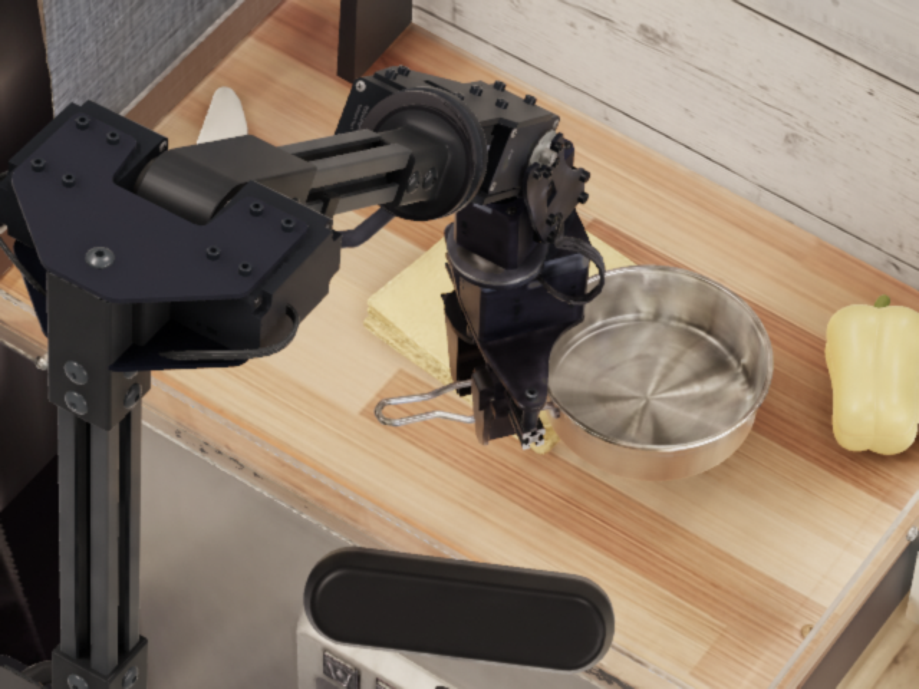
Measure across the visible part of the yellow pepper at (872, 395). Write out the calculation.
Real size ≈ 6.2 cm
Edges: (872, 306), (872, 450)
Size in the image = 450 − 306 = 144 px
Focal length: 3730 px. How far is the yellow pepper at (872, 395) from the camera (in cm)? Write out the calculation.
Depth = focal length × real size / size in the image = 3730 × 6.2 / 144 = 160.6 cm
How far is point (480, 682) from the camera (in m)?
1.661
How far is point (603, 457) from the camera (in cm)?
155.1
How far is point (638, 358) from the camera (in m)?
1.601
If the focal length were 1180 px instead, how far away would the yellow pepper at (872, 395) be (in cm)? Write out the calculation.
Depth = focal length × real size / size in the image = 1180 × 6.2 / 144 = 50.8 cm
